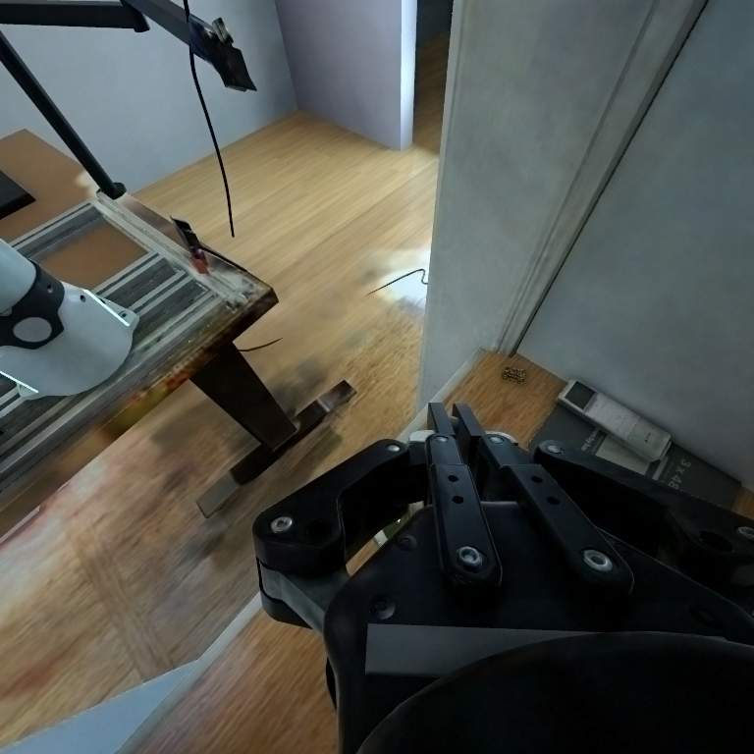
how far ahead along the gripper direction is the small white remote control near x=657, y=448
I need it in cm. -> 22.0 centimetres.
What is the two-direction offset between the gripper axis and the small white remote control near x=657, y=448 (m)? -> Right: 0.304 metres / down: 0.137 metres.
